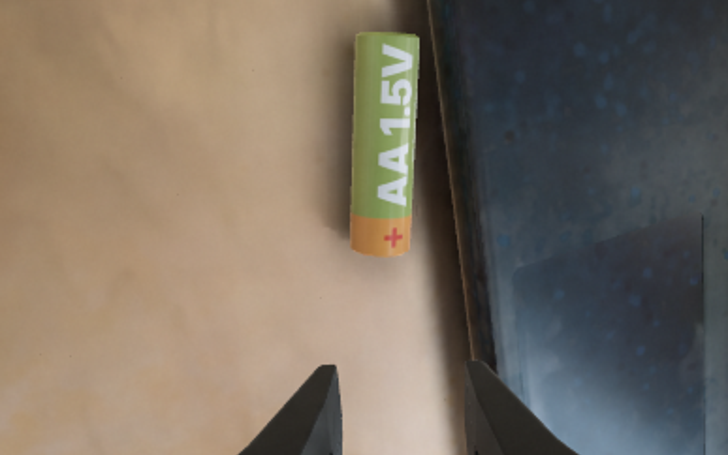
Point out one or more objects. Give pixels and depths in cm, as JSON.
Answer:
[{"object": "green battery", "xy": [395, 109], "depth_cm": 14.4}]

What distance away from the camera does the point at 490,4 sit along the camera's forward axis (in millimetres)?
146

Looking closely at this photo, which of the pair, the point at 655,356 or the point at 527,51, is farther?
the point at 655,356

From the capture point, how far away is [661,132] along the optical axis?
17.1 cm

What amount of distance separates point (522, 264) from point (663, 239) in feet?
0.15

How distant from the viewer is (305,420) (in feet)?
0.29

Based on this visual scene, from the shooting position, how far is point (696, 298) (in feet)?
0.62

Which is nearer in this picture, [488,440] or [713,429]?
[488,440]

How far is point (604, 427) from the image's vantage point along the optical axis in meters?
0.19

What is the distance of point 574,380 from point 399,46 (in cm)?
10.4

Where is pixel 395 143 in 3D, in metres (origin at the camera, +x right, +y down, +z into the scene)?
(0.007, -0.019, 0.146)

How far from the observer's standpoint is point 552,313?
0.17m

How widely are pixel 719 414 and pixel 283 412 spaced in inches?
6.75

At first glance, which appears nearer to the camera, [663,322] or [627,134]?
[627,134]

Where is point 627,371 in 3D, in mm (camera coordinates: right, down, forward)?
(76, 41, 187)

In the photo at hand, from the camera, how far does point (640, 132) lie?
0.17 meters

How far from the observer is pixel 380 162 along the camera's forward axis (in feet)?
0.48

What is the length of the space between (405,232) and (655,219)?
0.07 meters
